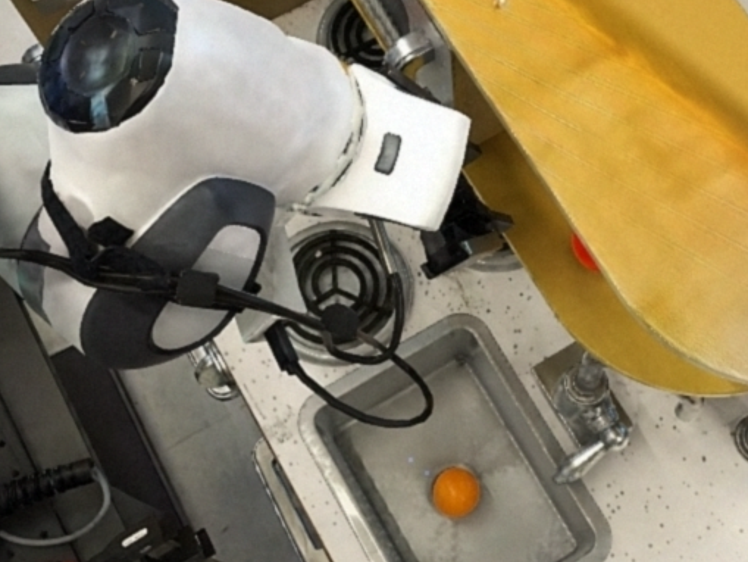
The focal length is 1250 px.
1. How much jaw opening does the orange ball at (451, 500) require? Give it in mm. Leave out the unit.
39
